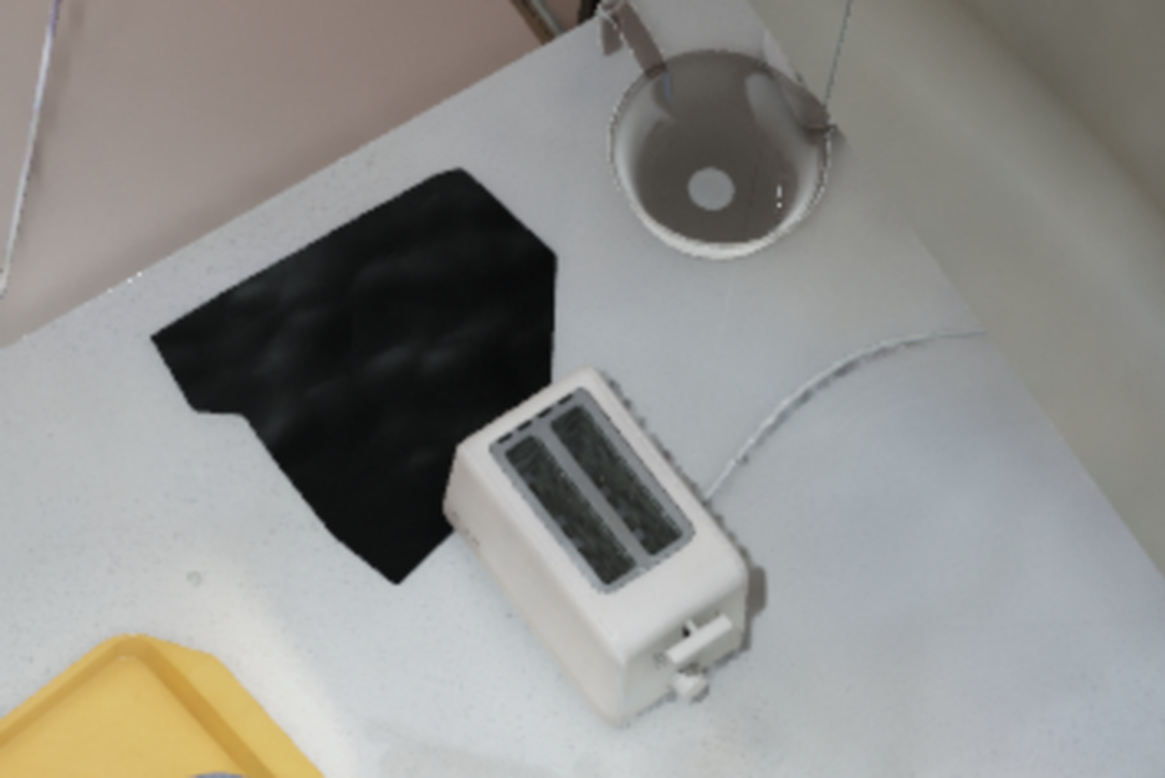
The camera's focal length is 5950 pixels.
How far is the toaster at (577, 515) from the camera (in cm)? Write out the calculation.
Actual size ≈ 25.6 cm
Opposite edges: (502, 416), (705, 683)
Apparent size = √((705 - 502)² + (683 - 416)²) = 335 px
Depth = focal length × actual size / apparent size = 5950 × 25.6 / 335 = 454.7 cm
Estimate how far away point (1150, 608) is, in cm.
460.3
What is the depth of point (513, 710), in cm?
452.0
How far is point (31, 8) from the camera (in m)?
5.603
